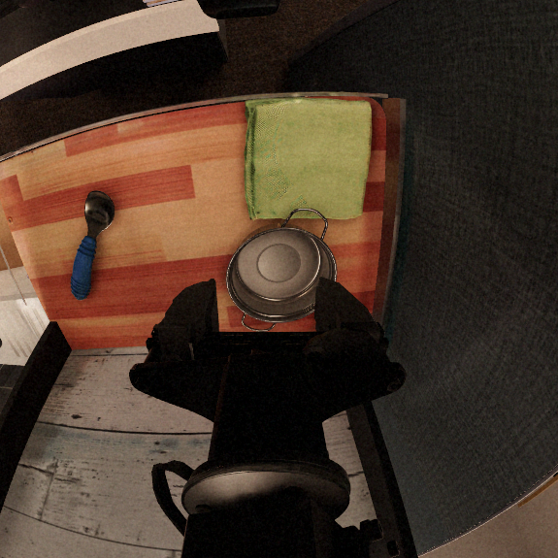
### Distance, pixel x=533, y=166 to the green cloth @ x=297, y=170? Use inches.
~6.9 inches

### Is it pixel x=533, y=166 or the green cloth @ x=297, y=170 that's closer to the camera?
pixel x=533, y=166

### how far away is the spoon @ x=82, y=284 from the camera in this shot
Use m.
~0.271 metres

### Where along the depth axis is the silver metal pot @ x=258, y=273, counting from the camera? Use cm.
~29.9 centimetres

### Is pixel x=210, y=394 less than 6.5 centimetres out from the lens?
no

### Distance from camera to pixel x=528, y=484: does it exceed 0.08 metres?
yes

